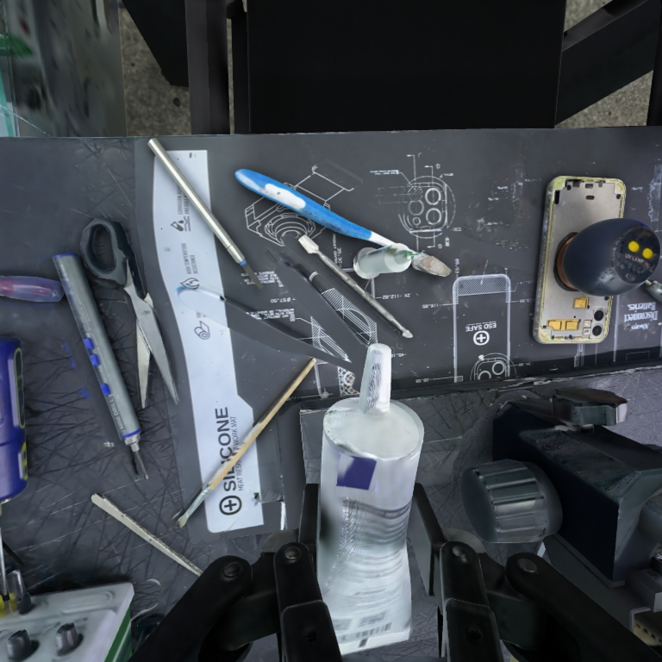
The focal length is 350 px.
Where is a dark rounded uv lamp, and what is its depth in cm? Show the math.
Position in the image: (619, 242)
Opposite edges: (611, 218), (611, 296)
Span in the image = 296 - 218 = 78 px
True span ~ 6.2 cm
Distance = focal length * true span / span in the image = 350 * 6.2 / 78 = 27.8 cm
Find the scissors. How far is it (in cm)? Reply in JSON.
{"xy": [120, 271], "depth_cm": 27.1}
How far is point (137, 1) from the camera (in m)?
0.617
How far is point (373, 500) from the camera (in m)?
0.120
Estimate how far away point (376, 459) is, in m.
0.114
